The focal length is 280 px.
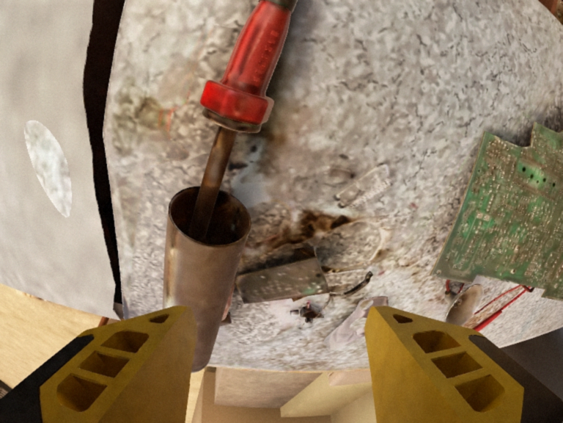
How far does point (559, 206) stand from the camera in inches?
5.88

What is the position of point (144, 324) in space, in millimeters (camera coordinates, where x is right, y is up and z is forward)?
(-40, -33, 71)

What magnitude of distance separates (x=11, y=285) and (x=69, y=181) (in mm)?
206

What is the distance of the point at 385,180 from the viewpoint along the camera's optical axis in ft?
0.547

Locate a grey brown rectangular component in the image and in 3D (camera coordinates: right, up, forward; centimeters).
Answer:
(299, 275), at (1.2, -4.3, 18.5)

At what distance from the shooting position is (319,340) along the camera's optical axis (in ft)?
0.922

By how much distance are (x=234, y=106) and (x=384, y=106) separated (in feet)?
0.276

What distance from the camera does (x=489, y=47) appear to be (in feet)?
0.379

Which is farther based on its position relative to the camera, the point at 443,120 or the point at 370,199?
the point at 370,199

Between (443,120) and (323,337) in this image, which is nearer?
(443,120)

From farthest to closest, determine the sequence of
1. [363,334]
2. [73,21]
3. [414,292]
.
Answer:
[363,334] > [414,292] > [73,21]

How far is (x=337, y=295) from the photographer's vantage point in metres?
0.232

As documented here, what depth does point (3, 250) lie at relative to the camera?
17.7 centimetres

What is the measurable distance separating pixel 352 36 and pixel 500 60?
0.104m

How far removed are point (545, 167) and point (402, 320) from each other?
0.189 m

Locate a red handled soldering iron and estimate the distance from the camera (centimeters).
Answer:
(240, 103), 10.3 centimeters

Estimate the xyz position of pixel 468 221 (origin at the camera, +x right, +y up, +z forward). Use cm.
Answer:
(13.4, -0.7, 16.9)

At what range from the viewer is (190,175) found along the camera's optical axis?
0.154 metres

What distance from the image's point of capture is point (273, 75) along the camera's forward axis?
126 mm
